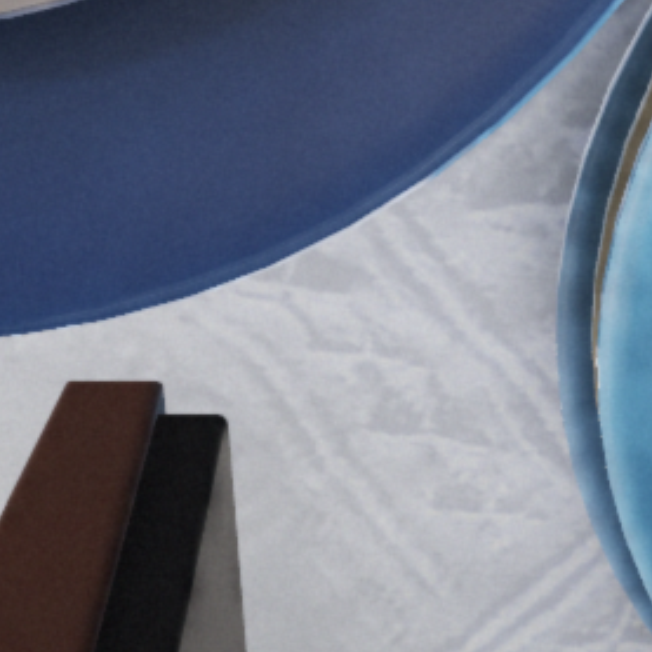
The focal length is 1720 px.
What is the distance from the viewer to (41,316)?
15.4 centimetres

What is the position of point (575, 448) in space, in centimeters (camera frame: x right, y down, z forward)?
(3.4, 1.6, 23.1)

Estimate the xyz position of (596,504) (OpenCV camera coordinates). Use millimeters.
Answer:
(37, 24, 236)

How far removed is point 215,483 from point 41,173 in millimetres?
99

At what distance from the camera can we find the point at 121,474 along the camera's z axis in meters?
0.072

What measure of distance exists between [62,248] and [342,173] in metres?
0.029

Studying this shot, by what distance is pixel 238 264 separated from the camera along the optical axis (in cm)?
14.7

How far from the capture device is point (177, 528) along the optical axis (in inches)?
2.75

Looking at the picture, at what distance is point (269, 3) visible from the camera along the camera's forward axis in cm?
17.0

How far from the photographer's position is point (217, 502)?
7.4 centimetres

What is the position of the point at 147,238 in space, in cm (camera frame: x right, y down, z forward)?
(-1.6, -0.8, 15.5)

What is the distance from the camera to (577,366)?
22.5 centimetres

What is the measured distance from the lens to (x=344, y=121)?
0.494 ft

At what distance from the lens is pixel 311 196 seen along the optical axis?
0.146 m
